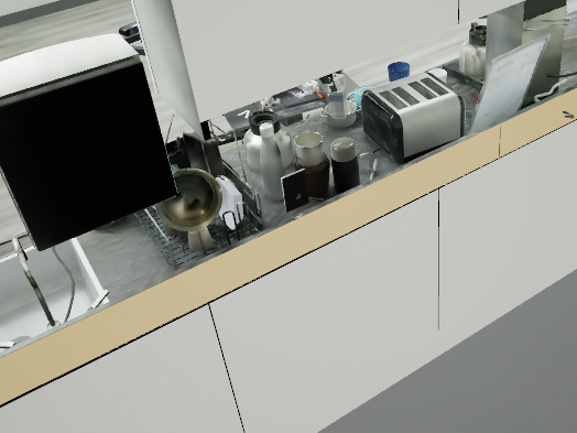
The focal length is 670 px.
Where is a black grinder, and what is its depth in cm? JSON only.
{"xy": [347, 177], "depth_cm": 208.3}
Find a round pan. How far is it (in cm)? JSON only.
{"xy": [197, 195], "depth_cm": 186.4}
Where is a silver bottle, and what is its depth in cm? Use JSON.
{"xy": [271, 163], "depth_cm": 204.9}
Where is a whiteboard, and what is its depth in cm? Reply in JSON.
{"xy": [499, 99], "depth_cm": 227.2}
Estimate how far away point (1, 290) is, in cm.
203.6
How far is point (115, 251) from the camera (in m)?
1.996
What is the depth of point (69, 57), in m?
1.458
